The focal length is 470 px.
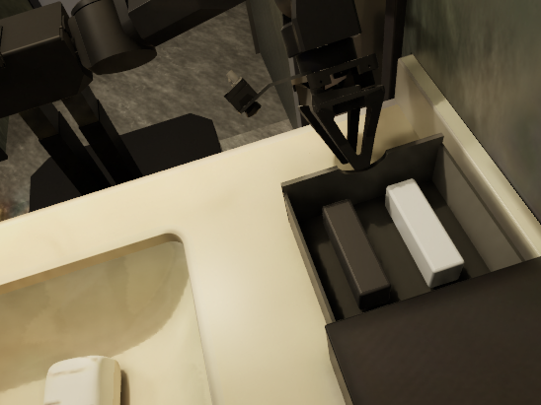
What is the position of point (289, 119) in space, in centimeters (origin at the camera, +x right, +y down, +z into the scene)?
(7.2, -31.3, 178.9)

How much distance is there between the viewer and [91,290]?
572mm

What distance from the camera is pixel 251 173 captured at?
1.871 ft

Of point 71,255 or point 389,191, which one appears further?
point 71,255

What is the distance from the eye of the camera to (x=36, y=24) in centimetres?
78.1

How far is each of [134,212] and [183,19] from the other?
345 millimetres

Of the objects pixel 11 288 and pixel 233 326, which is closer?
pixel 233 326

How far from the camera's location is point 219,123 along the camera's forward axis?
1.851 meters

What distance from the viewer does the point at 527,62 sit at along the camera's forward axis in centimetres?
36.4

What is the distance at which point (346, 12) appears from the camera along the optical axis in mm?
419

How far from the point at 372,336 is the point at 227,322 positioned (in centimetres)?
16.5

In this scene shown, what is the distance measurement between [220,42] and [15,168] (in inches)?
40.76

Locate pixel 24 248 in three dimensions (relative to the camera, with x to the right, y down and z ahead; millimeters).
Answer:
(-294, 55, 555)

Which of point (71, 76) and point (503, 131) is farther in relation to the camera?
point (71, 76)

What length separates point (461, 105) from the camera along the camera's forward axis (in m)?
0.483

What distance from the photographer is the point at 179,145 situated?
1461mm

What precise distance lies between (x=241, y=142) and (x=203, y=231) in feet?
4.168

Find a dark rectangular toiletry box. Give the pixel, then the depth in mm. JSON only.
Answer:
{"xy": [359, 262], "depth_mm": 434}
